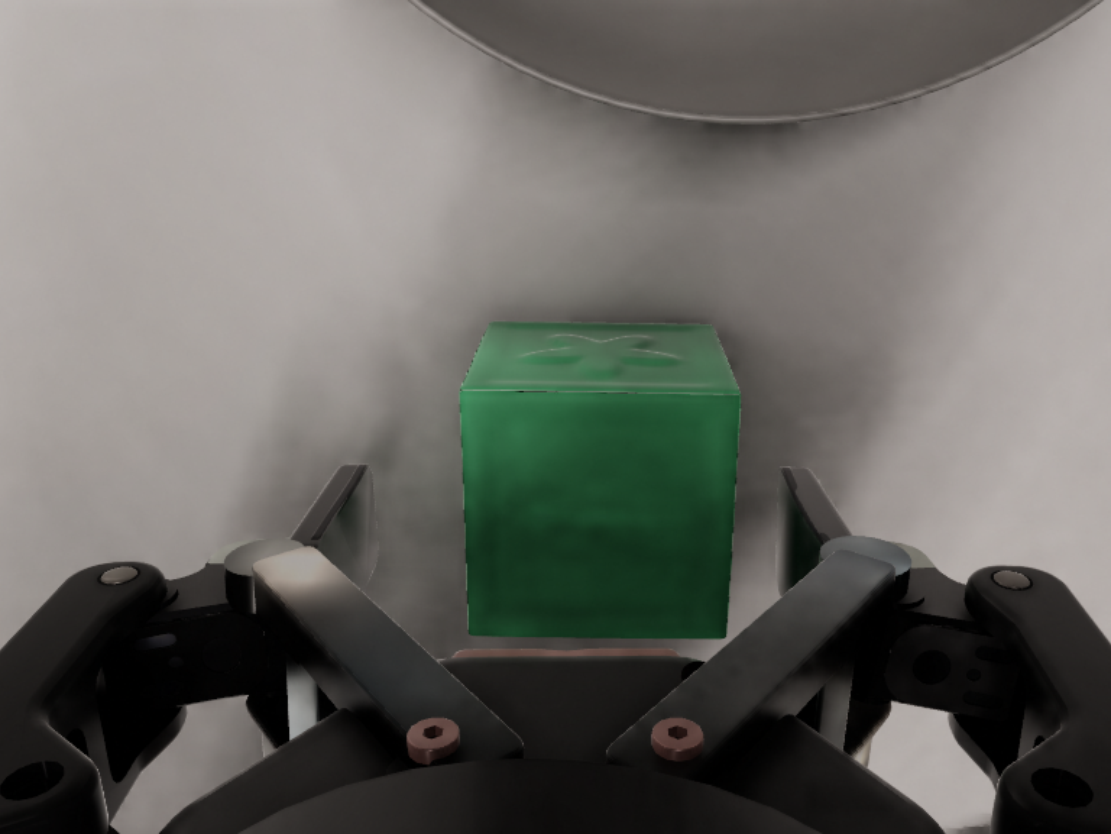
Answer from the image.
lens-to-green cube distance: 19.2 centimeters
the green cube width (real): 5.4 centimeters
